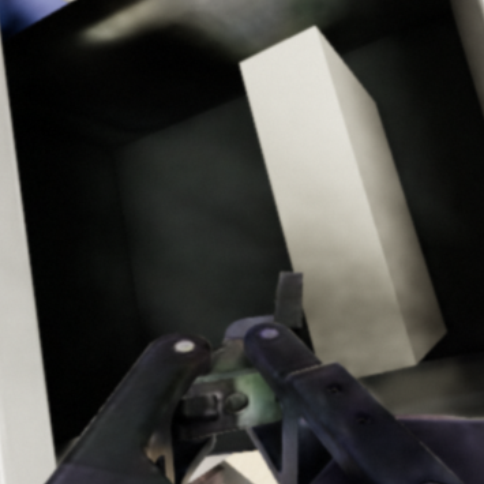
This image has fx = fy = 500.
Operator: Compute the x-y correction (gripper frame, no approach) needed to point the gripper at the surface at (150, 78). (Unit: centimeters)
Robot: Move 18.1 centimeters to the left and 6.7 centimeters up to align with the surface at (150, 78).
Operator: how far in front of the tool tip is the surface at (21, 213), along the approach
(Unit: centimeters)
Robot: Close to 10.2 centimeters.
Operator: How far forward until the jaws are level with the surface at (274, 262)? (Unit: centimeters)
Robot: The surface at (274, 262): 33.7 centimeters.
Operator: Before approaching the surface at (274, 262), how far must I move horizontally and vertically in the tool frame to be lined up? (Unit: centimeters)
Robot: Aligning the claw with the surface at (274, 262) in gripper coordinates takes 6.4 centimeters to the left and 11.9 centimeters down.
